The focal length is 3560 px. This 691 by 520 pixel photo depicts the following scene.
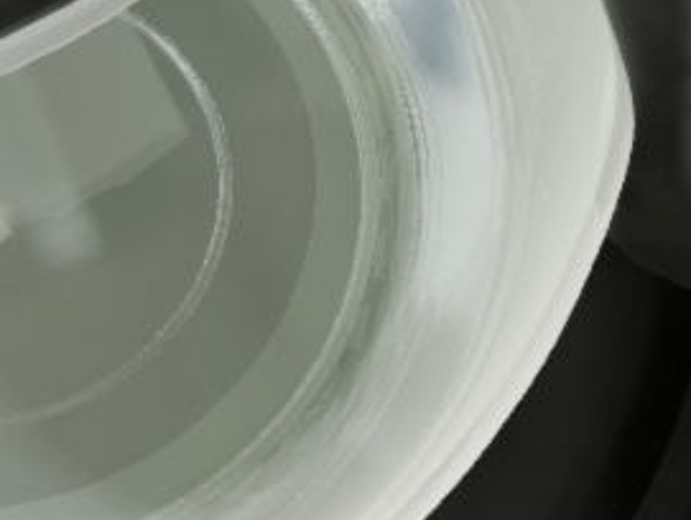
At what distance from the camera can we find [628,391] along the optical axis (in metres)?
0.404

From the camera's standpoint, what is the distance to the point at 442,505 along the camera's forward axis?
0.398 metres

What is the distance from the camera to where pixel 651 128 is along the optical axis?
34.8 centimetres

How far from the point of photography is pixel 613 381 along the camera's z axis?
0.404 meters
